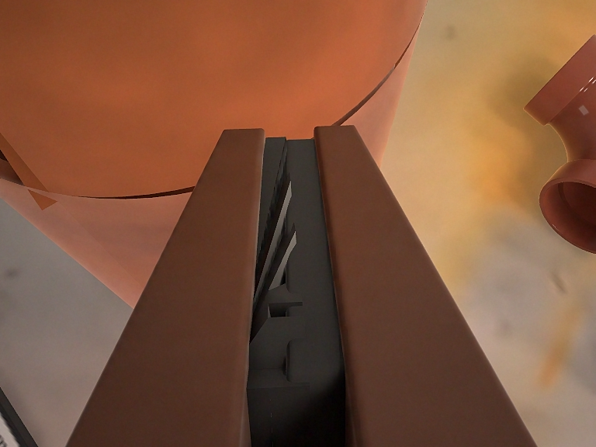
What's the length of the vector from the spot at (200,342) to the spot at (109,155)?
1. 12 centimeters
2. 6 centimeters
3. 24 centimeters
2.
Find the distance between the spot at (200,342) and the camera.
1. 6 centimeters
2. 3 centimeters
3. 2 centimeters
2.
Is the spot at (171,332) or is the spot at (109,155) the farther one from the camera?
1. the spot at (171,332)
2. the spot at (109,155)
2.
Is the spot at (89,201) at less than 4.6 centimeters from the camera?
1. Yes
2. No
2.
I'd like to know the distance between the spot at (72,28) and the spot at (89,201).
1. 4 centimeters
2. 8 centimeters
3. 6 centimeters
1.
